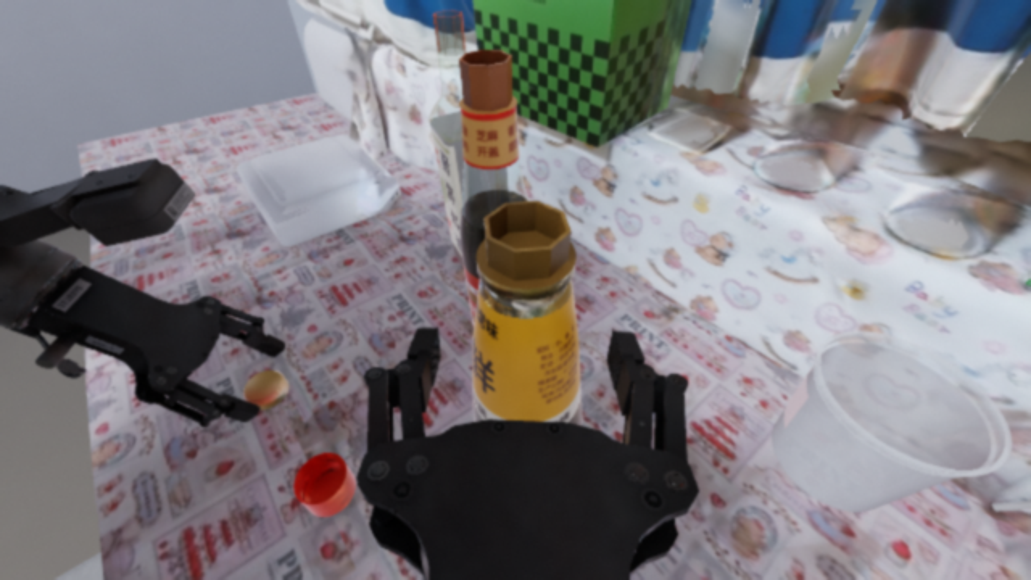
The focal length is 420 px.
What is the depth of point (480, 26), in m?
0.44
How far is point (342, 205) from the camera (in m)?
0.56
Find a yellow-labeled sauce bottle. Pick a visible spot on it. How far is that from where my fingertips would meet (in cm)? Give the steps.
Where the fingertips would meet: pixel (524, 340), depth ≈ 17.7 cm
Yellow-labeled sauce bottle: pixel (532, 366), depth ≈ 15.4 cm
Ahead = object depth - fingertip depth = 15.4 - 17.7 = -2.3 cm
Right of the fingertips ≈ 0.2 cm
Down from the fingertips ≈ 0.7 cm
Straight-line distance = sqrt(ahead^2 + right^2 + down^2) = sqrt((-2.3)^2 + 0.2^2 + 0.7^2) = 2.4 cm
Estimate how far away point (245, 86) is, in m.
1.60
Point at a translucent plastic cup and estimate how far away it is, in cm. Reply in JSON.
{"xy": [849, 432], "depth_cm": 26.2}
